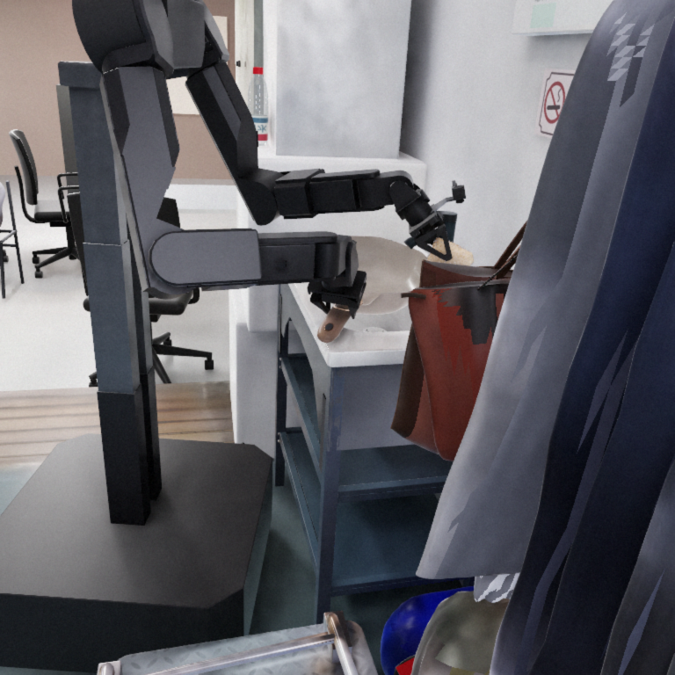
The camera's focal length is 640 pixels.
What distance is there between the spot at (35, 422) and the spot at (366, 110)? Report lengths in feet.
The straight-line distance between the spot at (35, 422) and the spot at (366, 110) is 5.3 feet.
What distance is there between the spot at (54, 445) and the spot at (384, 419)? Report lengths in feet.
The straight-line distance between the spot at (54, 445) and the spot at (384, 419) is 4.7 feet.
What distance is there between the spot at (435, 502) and the spot at (208, 421)? Report lengths in feet.
The straight-line distance between the spot at (435, 502) and the spot at (208, 421) is 3.3 feet.
Please report the distance between the lens and the spot at (208, 421). Report lengths in feet.
As far as I can tell, the spot at (208, 421) is 7.9 feet from the camera.
